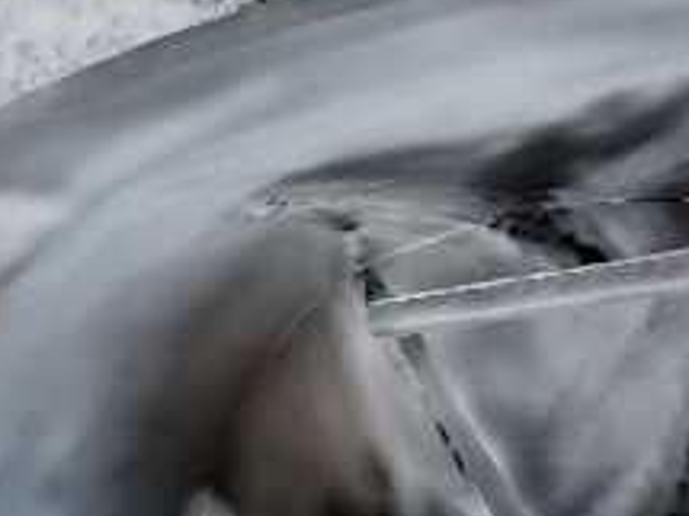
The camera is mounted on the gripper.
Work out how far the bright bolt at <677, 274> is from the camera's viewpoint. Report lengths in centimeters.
The camera is 11.4 cm from the bright bolt at <677, 274>.
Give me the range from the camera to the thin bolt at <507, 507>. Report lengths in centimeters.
Looks like 12.6 cm.
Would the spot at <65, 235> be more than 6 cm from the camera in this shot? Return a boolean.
true
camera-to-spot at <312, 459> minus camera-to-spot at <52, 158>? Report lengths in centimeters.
Around 6.6 cm deeper.
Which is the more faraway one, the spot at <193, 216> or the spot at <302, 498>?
The spot at <302, 498> is deeper.
